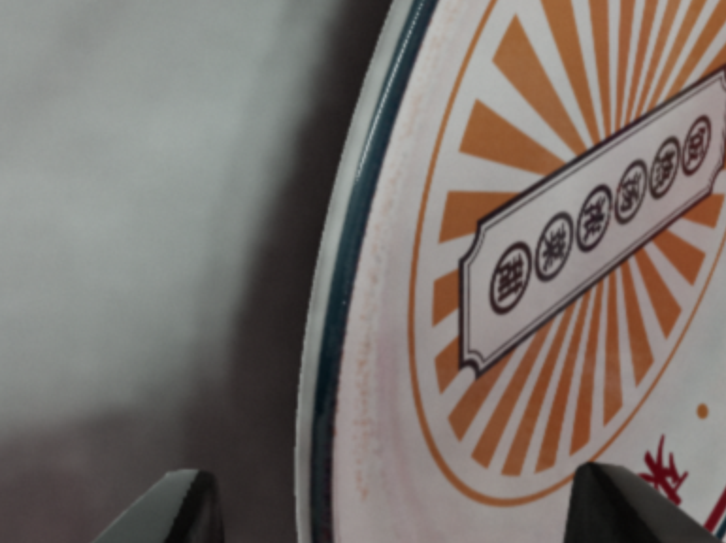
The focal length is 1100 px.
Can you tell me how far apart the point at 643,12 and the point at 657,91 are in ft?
0.061

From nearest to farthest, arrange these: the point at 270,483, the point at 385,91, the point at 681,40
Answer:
the point at 385,91, the point at 270,483, the point at 681,40

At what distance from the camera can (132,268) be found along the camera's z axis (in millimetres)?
125

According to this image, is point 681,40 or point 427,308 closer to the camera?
point 427,308

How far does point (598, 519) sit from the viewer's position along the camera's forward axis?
0.328 ft

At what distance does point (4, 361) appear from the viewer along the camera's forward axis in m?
0.115

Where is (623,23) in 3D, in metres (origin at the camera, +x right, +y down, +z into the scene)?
(0.044, -0.042, 0.186)

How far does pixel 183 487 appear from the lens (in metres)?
0.101

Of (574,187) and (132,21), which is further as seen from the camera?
(574,187)

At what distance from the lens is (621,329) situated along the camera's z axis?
22.4cm

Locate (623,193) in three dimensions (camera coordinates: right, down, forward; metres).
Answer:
(0.048, -0.015, 0.206)

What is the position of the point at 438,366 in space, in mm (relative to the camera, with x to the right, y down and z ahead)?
(12, 15, 172)

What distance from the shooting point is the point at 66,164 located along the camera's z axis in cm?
11.4

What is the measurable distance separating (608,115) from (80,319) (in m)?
0.107

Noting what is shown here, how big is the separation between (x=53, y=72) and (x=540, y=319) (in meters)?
0.110

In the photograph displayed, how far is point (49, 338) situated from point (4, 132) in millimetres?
24

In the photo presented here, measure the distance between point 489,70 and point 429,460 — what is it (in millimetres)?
63

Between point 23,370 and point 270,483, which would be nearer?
point 23,370

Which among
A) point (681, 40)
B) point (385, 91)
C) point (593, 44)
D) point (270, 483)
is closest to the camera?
point (385, 91)

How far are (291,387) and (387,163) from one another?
0.038 m

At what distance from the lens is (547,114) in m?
0.176

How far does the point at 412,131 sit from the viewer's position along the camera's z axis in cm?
14.5

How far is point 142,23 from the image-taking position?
0.381ft
